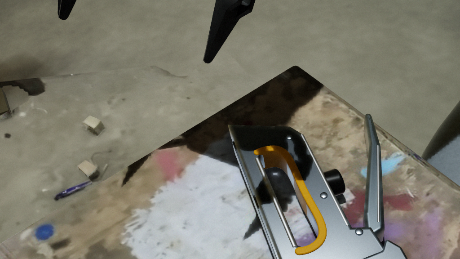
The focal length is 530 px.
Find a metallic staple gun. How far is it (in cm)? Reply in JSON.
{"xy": [290, 143], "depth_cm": 40.2}
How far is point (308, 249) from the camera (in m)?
0.345
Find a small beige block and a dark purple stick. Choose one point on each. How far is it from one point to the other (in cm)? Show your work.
Small beige block: pixel (94, 129), depth ≈ 113.9 cm
Dark purple stick: pixel (70, 190), depth ≈ 106.5 cm
Offset in the image plane ≈ 12.5 cm
Depth offset = 113.9 − 106.5 = 7.4 cm
Total distance = √(offset in the image plane² + depth offset²) = √(12.5² + 7.4²) = 14.5 cm
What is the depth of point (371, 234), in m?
0.346
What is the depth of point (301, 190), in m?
0.373
